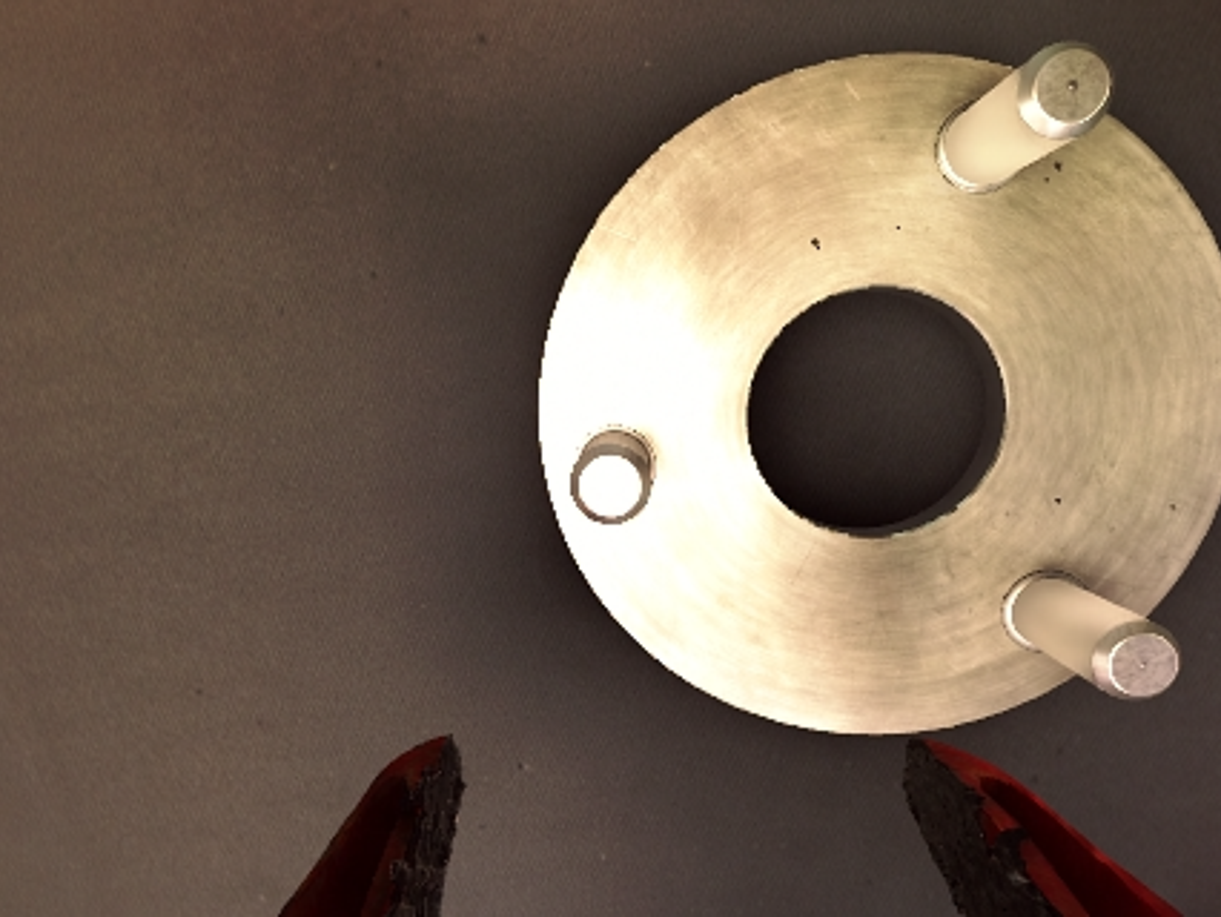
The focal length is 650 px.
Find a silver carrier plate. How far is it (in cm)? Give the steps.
Position in the image: (778, 184)
Edge pixels: (870, 54), (913, 733)
Size in pixels = sqrt((913 - 870)**2 + (733 - 54)**2) = 680 px
Real size ~ 13.7 cm
Distance = focal length * real size / size in pixels = 650 * 13.7 / 680 = 13.1 cm
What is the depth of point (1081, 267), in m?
0.12
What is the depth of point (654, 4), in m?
0.13
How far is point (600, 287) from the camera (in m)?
0.13
